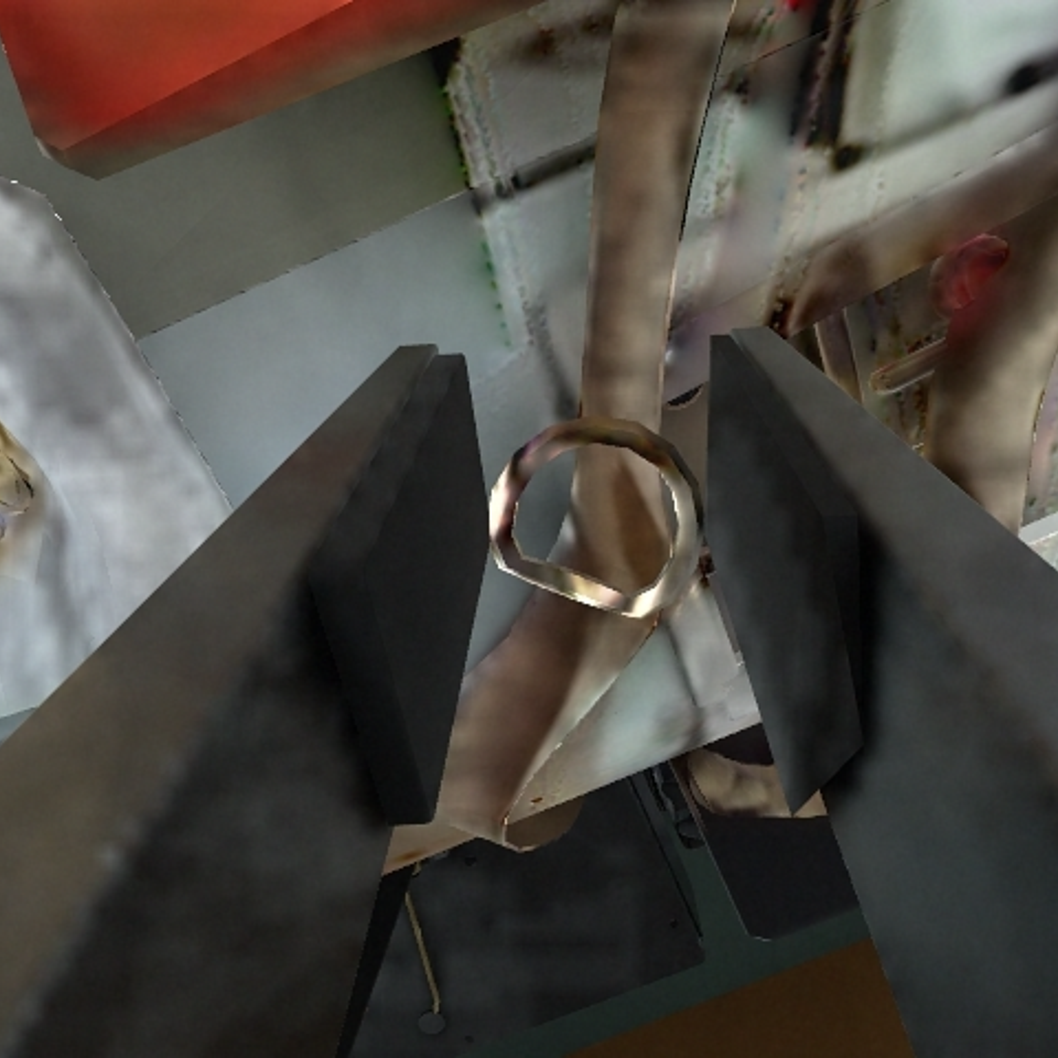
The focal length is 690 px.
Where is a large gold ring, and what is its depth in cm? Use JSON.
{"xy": [552, 578], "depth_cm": 8.3}
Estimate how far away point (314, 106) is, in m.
0.114
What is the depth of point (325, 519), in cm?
4.1
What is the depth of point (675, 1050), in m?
1.015
